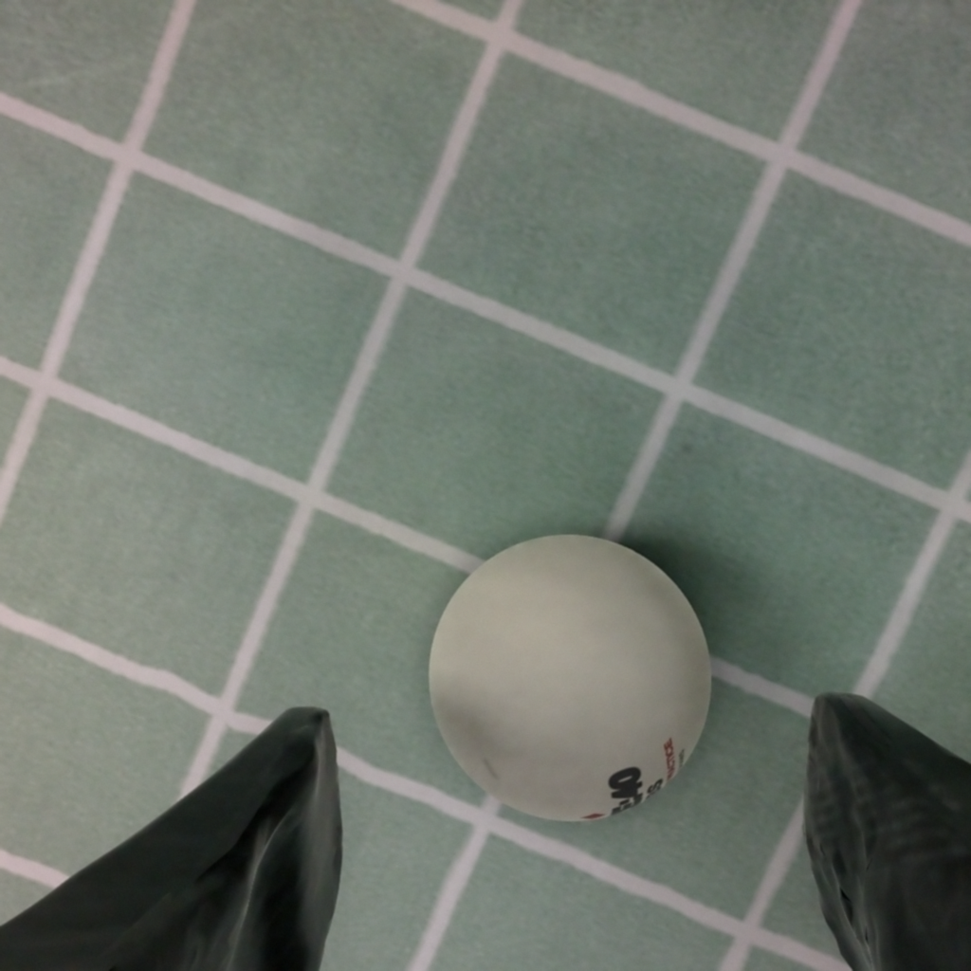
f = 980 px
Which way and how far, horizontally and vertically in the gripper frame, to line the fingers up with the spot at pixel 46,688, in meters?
left 0.087, down 0.014
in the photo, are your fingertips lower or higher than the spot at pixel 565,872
higher
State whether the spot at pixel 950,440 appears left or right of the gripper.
right
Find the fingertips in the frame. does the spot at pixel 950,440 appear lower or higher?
higher
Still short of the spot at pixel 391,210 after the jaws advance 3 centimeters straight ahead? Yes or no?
yes
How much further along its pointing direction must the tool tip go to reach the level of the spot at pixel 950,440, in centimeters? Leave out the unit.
4.9
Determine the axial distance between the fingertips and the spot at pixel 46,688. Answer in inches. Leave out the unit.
1.7
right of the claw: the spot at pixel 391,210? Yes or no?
no
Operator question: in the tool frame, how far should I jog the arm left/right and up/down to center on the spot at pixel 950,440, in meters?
right 0.061, up 0.029
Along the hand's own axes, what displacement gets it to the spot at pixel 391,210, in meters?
left 0.028, up 0.065, forward 0.057
